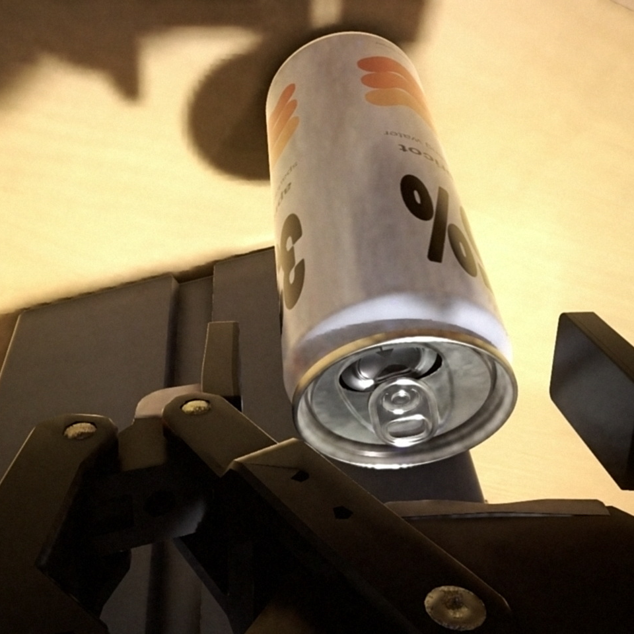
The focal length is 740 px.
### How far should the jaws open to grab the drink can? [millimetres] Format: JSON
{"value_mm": 53}

